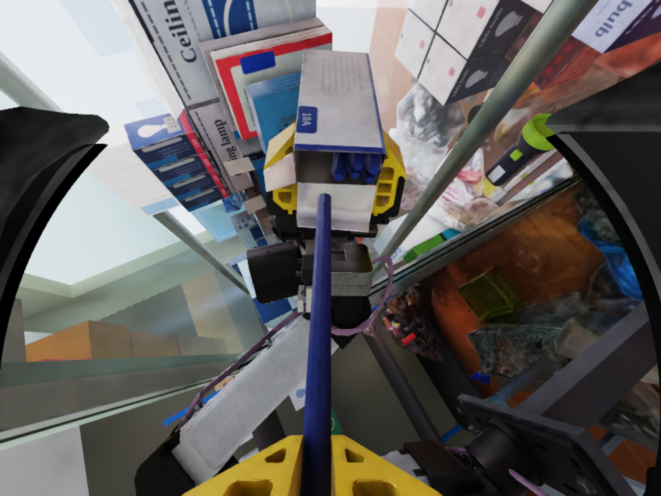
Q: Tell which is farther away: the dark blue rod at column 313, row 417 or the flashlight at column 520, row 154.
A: The flashlight is more distant.
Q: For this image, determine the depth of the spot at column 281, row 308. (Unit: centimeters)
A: Depth: 77.3 centimeters.
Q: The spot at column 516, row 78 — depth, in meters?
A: Depth: 0.146 meters.
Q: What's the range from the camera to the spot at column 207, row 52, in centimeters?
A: Looks like 25.3 centimeters.
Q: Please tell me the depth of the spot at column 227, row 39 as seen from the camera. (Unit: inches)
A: Close to 10.3 inches.
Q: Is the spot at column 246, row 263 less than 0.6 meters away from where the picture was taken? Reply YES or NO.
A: NO
